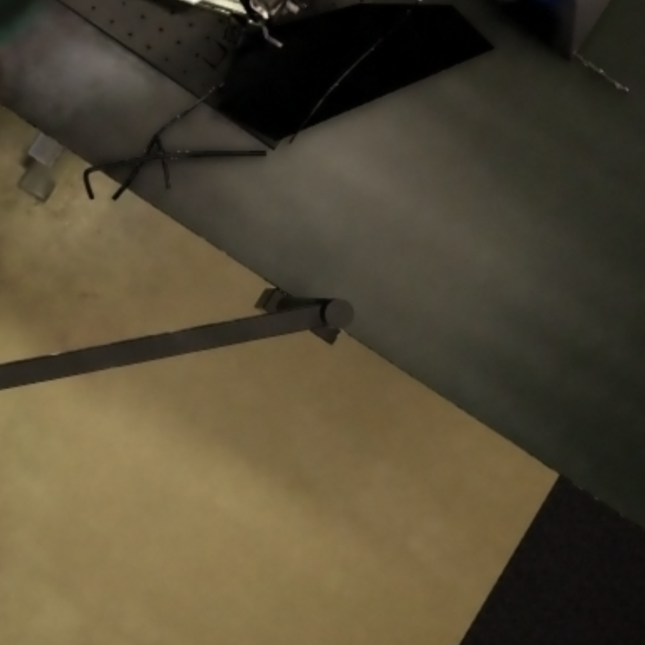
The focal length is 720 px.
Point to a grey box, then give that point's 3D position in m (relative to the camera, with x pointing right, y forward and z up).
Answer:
(577,10), at (0.301, 0.858, 0.371)

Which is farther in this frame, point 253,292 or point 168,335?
point 253,292

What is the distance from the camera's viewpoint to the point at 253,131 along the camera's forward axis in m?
0.841

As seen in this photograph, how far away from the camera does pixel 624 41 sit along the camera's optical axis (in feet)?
3.201

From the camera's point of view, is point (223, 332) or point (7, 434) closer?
point (223, 332)

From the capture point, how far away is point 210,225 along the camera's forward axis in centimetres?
84.5

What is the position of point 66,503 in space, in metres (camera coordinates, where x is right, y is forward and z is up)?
(-0.625, 1.748, -0.439)

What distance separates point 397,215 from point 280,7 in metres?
0.287

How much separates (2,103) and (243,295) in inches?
42.42

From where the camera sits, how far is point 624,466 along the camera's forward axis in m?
0.999

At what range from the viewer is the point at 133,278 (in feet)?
5.755

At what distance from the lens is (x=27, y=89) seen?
0.783 metres

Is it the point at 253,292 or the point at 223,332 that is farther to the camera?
the point at 253,292

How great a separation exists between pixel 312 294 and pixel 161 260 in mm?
977

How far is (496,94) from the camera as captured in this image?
0.932 metres

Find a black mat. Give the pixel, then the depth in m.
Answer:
(257, 66), 0.828 m

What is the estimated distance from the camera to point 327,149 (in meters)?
0.878

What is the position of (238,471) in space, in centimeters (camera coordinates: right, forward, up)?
(-21.5, 185.0, -37.4)

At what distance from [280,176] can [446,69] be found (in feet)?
0.849
